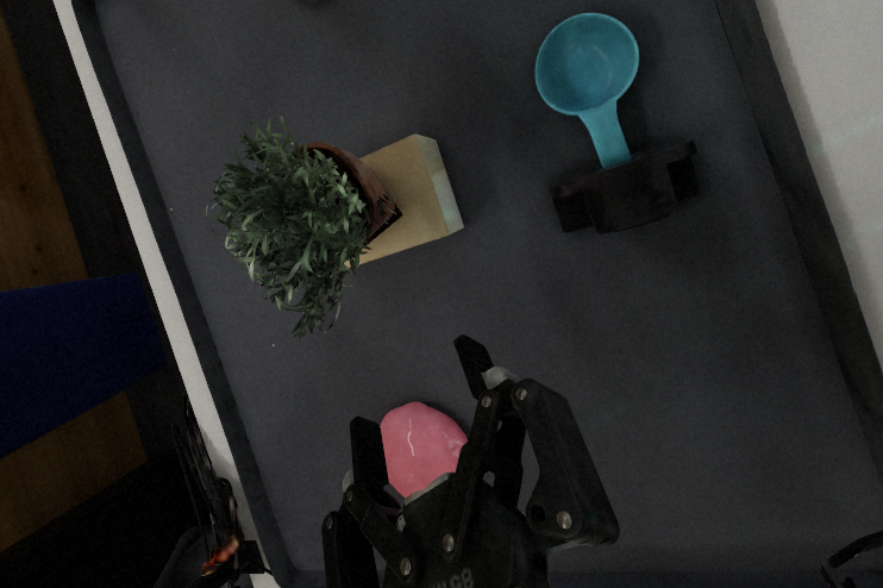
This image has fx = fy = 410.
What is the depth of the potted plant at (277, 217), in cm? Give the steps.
True size ≈ 9.5 cm
Opposite edges: (216, 179), (355, 267)
Size in pixels = √((355 − 216)² + (267 − 179)²) = 165 px
Distance from the camera = focal length × true size ÷ size in pixels = 410 × 9.5 ÷ 165 = 23.6 cm
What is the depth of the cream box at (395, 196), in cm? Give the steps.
True size ≈ 8.7 cm
Opposite edges: (379, 148), (412, 247)
Size in pixels = √((412 − 379)² + (247 − 148)²) = 104 px
Distance from the camera = focal length × true size ÷ size in pixels = 410 × 8.7 ÷ 104 = 34.3 cm
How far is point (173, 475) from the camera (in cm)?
159.5
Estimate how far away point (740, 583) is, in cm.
33.5
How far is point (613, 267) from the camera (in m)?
0.346
